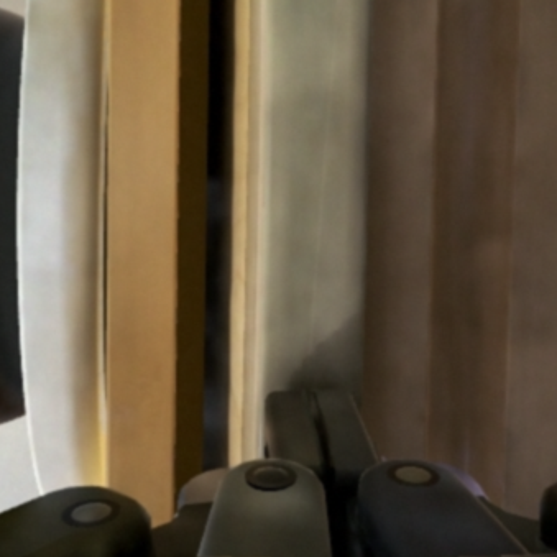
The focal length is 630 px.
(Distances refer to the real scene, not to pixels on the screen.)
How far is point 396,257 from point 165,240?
6.0 centimetres

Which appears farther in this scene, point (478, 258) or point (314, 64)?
point (478, 258)

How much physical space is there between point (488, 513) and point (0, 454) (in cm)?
77.7

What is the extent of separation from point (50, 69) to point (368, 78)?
8.8 centimetres

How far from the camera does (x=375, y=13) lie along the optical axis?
151 mm

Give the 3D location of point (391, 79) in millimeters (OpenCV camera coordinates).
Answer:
(28, -49, 154)

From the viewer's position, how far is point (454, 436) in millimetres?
182

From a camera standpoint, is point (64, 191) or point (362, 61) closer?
point (362, 61)

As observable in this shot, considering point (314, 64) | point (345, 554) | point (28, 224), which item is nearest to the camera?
point (345, 554)

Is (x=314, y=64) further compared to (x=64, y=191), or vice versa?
(x=64, y=191)

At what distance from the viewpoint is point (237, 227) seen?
0.547 ft

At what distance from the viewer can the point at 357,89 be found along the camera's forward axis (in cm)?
11.4

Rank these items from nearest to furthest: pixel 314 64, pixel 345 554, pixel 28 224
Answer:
pixel 345 554 < pixel 314 64 < pixel 28 224

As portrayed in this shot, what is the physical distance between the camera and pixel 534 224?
0.545 ft

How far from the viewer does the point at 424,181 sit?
15.9cm

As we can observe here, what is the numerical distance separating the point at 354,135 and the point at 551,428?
4.16 inches

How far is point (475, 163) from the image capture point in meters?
0.172

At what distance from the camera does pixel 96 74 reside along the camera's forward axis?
0.166 meters

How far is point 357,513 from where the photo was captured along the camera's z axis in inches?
2.91

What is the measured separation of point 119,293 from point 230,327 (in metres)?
0.033

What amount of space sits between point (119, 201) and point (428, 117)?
8.2 cm

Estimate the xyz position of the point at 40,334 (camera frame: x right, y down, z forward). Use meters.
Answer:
(-0.062, 0.014, 0.164)

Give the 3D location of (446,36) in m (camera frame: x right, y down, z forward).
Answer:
(0.045, -0.065, 0.167)
